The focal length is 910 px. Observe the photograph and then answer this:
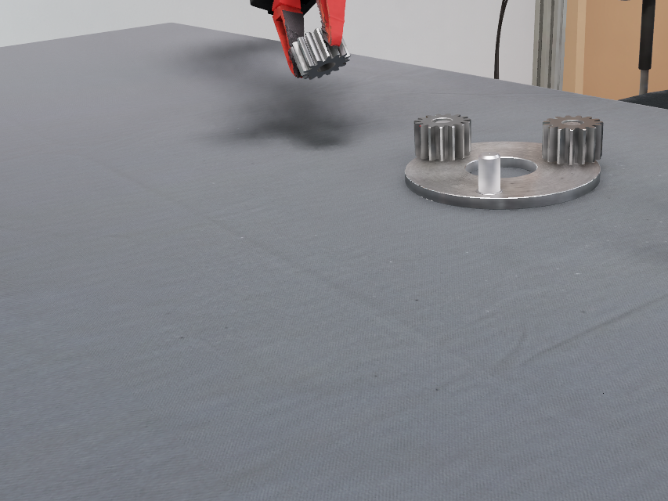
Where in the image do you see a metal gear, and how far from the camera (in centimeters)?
(313,48), 70.9 centimeters

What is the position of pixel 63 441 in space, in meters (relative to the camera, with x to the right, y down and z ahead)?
(-0.109, 0.077, 0.368)

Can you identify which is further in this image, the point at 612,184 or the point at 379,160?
the point at 379,160

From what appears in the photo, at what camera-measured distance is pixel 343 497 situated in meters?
0.323

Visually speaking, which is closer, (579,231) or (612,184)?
(579,231)

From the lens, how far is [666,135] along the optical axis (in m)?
0.725

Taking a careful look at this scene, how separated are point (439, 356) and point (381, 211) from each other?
20.2 centimetres

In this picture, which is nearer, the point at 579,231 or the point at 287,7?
the point at 579,231

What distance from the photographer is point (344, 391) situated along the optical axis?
0.390 meters

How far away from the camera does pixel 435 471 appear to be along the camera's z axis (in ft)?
1.094

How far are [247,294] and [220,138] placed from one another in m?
0.341

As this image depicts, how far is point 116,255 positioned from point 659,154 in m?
0.404

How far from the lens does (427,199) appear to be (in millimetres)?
617

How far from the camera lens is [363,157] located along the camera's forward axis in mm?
721

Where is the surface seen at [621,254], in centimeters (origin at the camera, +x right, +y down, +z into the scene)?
(16.2, 0.2, 50.9)

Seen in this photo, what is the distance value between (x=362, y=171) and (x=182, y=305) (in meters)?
0.246

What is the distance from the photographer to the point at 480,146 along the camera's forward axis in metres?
0.700

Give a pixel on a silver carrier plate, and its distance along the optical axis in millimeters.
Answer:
(451, 188), 611 millimeters

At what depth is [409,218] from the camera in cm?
58.4
